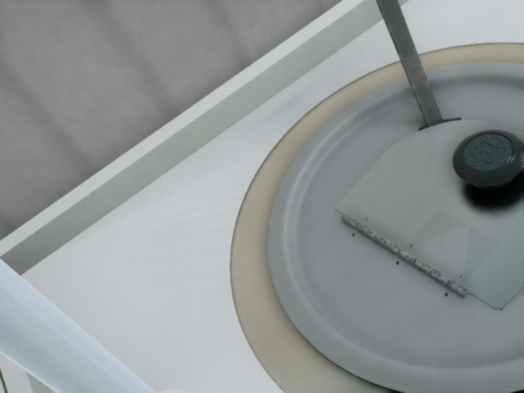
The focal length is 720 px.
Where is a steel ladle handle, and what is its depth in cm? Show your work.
Location: (422, 90)
Opposite edges: (401, 64), (420, 57)
Size in the image = √((420 - 401)² + (64 - 57)²) = 20 px
True size ≈ 1.4 cm
Distance = focal length · true size / size in the image = 720 · 1.4 / 20 = 50.4 cm
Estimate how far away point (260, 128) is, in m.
0.565
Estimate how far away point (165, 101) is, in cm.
56.7
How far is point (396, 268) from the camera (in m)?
0.442
